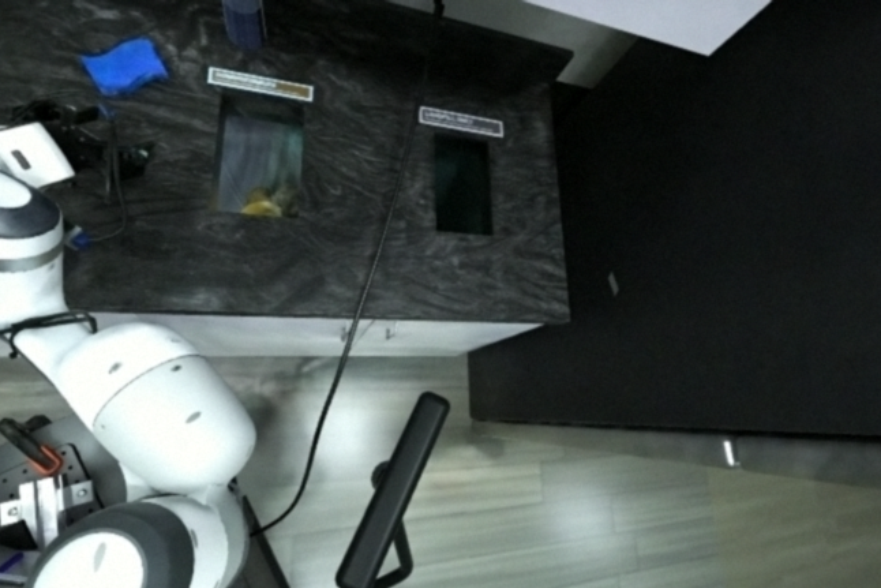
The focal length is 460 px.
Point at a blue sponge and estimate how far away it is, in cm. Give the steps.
Pixel: (137, 55)
Endpoints: (116, 47), (134, 91)
Size in pixels = √((134 − 116)² + (91 − 47)²) = 48 px
Actual size ≈ 7.7 cm
Distance = focal length × actual size / size in pixels = 460 × 7.7 / 48 = 73.8 cm
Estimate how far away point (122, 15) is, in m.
0.82
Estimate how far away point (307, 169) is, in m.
0.87
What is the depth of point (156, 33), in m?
0.83
